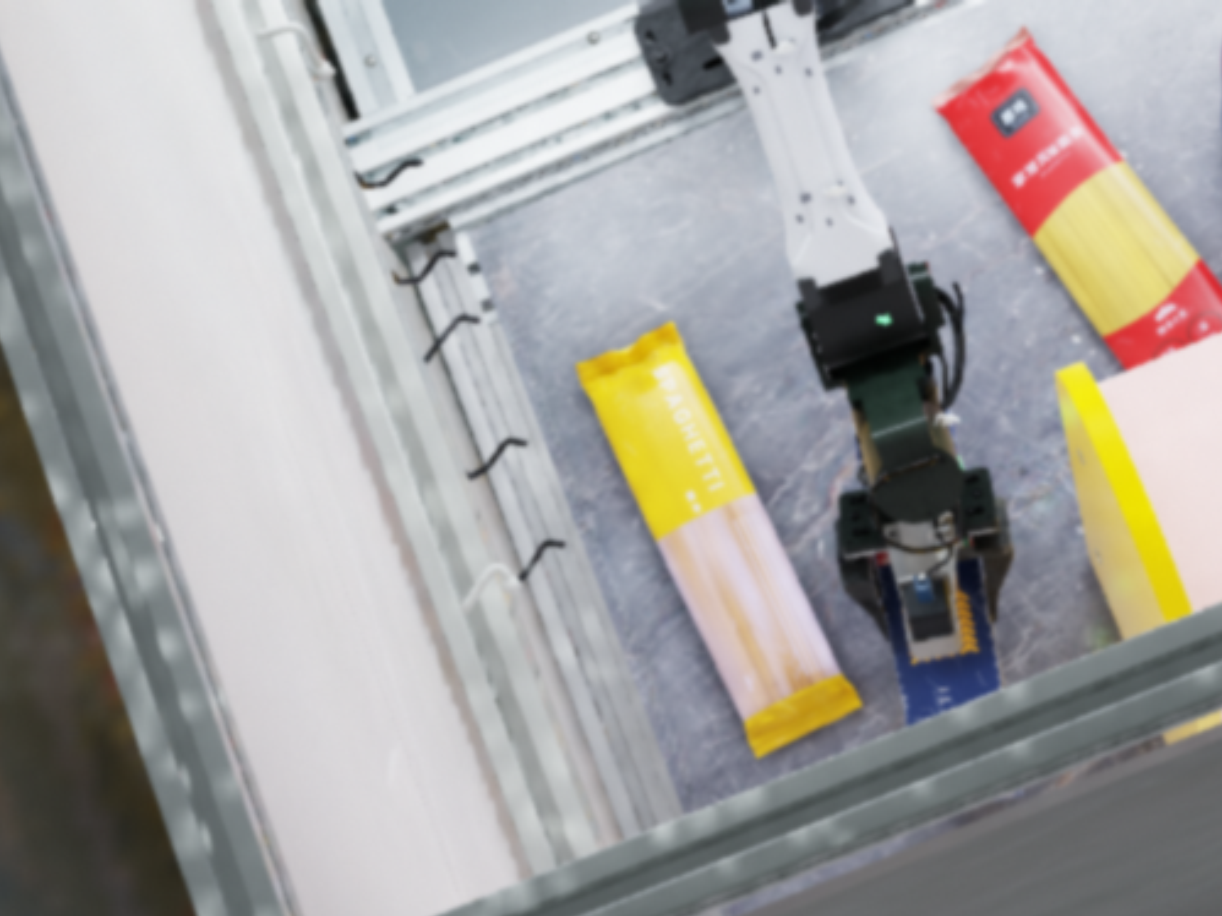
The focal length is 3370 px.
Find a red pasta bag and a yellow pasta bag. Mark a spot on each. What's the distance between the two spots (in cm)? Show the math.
Red pasta bag: at (1027, 108), depth ≈ 235.5 cm
Yellow pasta bag: at (794, 699), depth ≈ 232.1 cm
Difference across the image ≈ 44.5 cm
Depth difference = 235.5 - 232.1 = 3.4 cm
Straight-line distance = √(difference across the image² + depth difference²) = √(44.5² + 3.4²) = 44.6 cm
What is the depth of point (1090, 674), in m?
1.13
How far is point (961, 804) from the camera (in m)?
1.15
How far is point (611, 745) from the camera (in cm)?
240.9
